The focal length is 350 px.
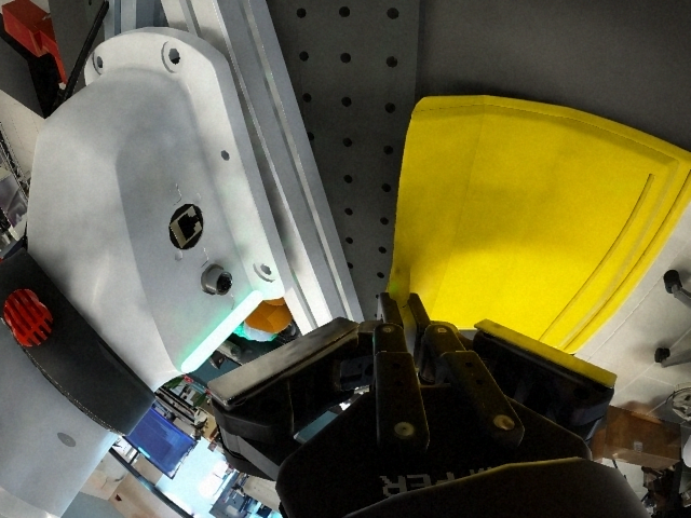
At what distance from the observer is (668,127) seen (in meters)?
0.110

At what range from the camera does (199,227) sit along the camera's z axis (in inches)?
6.63

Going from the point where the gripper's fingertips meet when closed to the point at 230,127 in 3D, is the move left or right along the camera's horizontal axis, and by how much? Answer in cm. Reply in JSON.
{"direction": "left", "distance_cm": 7.9}

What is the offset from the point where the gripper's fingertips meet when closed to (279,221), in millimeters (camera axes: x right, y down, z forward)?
(-67, -47, 31)

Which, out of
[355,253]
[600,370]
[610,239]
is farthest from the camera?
[355,253]

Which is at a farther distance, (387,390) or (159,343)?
(159,343)

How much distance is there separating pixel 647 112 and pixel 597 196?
0.054m

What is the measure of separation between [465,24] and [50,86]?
1711 mm

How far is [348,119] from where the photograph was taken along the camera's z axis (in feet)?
0.603

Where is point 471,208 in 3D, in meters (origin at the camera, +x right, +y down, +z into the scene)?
(0.067, -0.027, 0.176)

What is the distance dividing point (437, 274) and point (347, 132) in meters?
0.100

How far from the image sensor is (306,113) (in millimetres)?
193

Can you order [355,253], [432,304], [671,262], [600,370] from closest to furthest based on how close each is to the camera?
[600,370]
[432,304]
[355,253]
[671,262]

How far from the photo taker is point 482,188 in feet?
0.546

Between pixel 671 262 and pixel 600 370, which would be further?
pixel 671 262

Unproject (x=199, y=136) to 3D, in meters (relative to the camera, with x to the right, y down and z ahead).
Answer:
(-0.072, -0.060, 0.152)

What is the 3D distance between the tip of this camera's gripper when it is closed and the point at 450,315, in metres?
0.084

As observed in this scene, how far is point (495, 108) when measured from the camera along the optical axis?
13.8 cm

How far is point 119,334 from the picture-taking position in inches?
5.55

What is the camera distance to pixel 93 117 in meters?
0.114

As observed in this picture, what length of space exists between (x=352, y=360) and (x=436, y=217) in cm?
8.5

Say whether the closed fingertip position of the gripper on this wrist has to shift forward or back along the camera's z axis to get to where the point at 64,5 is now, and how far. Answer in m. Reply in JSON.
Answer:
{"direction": "forward", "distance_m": 0.041}

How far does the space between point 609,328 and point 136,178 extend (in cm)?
141.5

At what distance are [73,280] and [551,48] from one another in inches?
9.70

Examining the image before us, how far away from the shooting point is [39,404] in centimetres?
10.8

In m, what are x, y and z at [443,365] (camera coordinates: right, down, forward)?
(0.032, 0.034, 0.105)

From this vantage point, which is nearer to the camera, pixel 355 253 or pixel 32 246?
pixel 32 246
